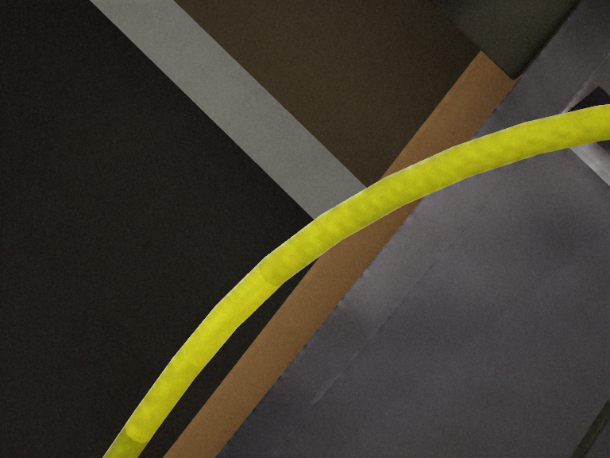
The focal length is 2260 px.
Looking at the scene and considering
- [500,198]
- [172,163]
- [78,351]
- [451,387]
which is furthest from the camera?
[172,163]

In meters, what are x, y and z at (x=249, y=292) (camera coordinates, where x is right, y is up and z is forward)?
(-0.014, -0.016, 0.569)

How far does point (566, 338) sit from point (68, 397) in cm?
75.4

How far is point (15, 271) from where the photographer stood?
4.962 ft

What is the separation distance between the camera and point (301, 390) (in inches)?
33.13

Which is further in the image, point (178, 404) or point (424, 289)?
point (178, 404)

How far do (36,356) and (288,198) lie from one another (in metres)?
0.280

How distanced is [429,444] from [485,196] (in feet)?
0.364

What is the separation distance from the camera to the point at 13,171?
1566mm

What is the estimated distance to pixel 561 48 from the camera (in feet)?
2.323

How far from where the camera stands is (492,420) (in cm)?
79.4

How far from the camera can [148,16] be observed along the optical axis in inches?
66.24

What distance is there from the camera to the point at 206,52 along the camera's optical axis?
1.665m

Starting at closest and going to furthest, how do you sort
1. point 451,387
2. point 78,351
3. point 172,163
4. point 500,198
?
point 500,198 → point 451,387 → point 78,351 → point 172,163

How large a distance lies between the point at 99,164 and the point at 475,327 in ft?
2.815

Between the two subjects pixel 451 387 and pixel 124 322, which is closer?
pixel 451 387

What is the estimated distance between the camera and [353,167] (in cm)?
113.4

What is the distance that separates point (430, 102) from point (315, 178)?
0.700 m

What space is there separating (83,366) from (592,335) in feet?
2.555

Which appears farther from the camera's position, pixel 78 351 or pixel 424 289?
pixel 78 351

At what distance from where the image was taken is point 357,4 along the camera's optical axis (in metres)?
0.938

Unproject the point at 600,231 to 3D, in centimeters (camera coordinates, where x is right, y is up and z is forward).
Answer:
(9.5, -0.1, 73.1)

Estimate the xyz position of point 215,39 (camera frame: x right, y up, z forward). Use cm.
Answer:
(-4.6, 9.7, 115.5)
